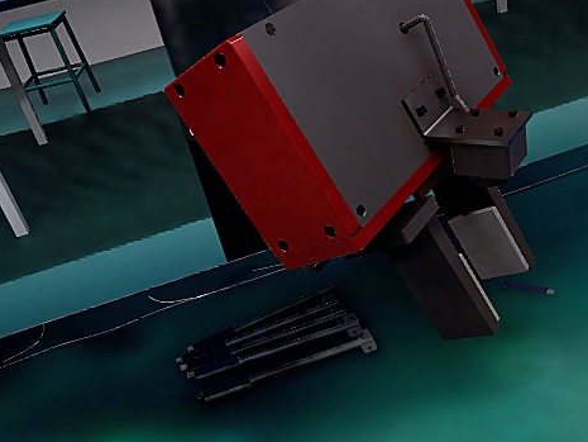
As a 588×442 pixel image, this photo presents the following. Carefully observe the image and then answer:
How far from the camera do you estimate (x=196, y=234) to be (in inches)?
80.85

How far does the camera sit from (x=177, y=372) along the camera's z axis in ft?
1.187

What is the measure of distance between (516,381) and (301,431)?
0.105 m

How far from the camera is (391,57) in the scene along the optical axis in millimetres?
255

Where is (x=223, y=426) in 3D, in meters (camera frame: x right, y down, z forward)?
(-0.035, 0.101, 0.321)

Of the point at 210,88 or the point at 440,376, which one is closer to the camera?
the point at 210,88

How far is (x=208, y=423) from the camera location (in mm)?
324

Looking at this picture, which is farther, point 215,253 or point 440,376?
point 215,253

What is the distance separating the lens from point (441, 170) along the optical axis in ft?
0.878

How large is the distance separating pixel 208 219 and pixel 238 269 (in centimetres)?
170.3

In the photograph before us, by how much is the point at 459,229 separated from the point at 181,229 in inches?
72.71

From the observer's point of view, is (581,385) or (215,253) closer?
(581,385)

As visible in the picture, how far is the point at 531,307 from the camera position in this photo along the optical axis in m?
0.341

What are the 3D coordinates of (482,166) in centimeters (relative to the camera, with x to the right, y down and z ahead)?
(7.4, -2.1, 24.8)

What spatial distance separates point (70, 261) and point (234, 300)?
5.935ft

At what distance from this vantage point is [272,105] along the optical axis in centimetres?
20.9

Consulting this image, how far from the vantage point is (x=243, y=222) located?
618 mm
